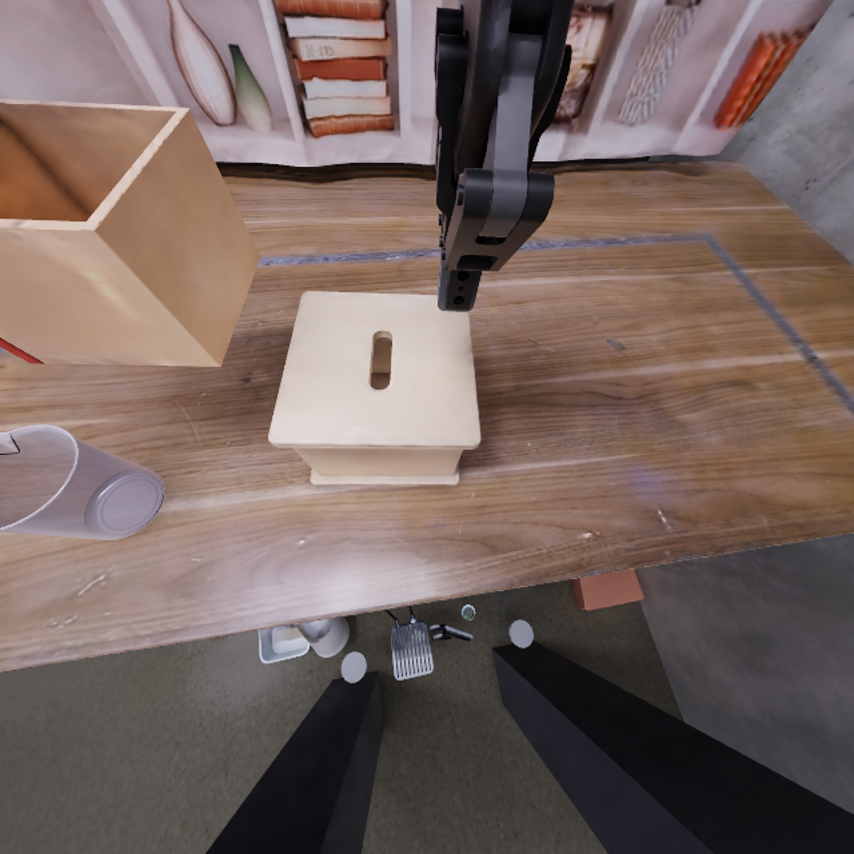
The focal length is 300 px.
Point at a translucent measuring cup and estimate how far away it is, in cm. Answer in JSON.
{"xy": [82, 485], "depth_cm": 21.5}
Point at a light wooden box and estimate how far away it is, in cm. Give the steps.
Pixel: (399, 416)
Edge pixels: (280, 388), (476, 388)
Size in pixels = 476 - 280 = 196 px
Physical size ≈ 14.9 cm
Distance from the camera = focal length * physical size / size in pixels = 300 * 14.9 / 196 = 22.8 cm
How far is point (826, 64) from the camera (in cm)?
52.9
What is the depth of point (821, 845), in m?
0.252
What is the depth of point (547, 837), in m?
0.800
